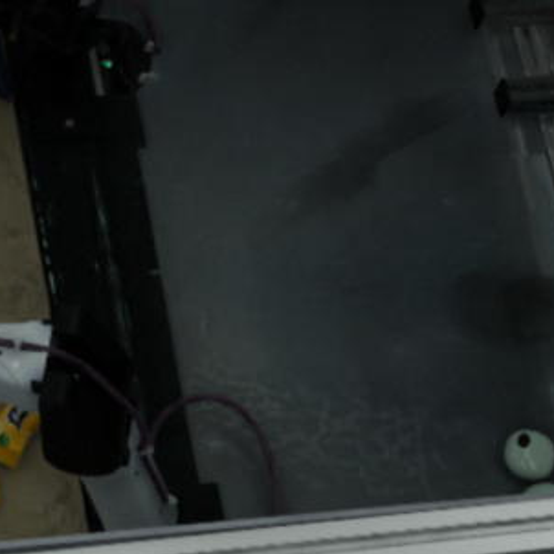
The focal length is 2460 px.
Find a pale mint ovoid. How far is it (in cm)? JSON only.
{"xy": [538, 457], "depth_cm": 241.4}
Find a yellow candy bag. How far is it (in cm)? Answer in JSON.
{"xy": [8, 448], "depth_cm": 235.7}
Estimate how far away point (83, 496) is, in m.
2.379
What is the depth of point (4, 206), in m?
2.496
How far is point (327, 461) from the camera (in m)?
2.414
